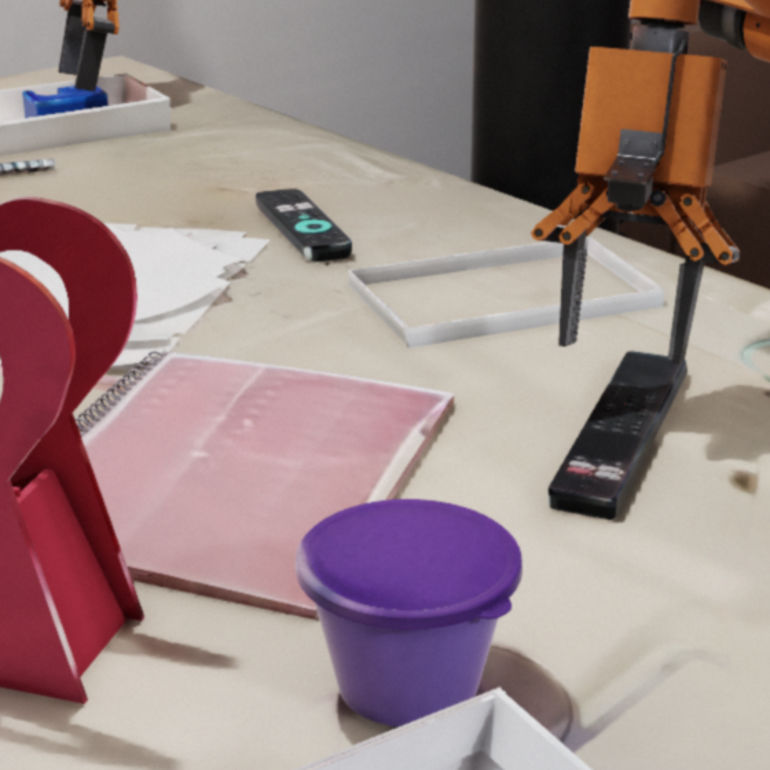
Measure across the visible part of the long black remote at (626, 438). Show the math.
Physical size ≈ 4.7 cm
Edge pixels: (587, 419), (648, 449)
Size in the image = √((648 - 587)² + (449 - 419)²) = 68 px
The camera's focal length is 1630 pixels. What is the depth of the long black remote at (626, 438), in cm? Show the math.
Depth = focal length · physical size / size in the image = 1630 · 4.7 / 68 = 112.7 cm
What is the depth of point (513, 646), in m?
0.87
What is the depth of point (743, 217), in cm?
269.6
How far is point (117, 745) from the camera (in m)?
0.80
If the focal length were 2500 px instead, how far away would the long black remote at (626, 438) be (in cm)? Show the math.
Depth = focal length · physical size / size in the image = 2500 · 4.7 / 68 = 172.8 cm
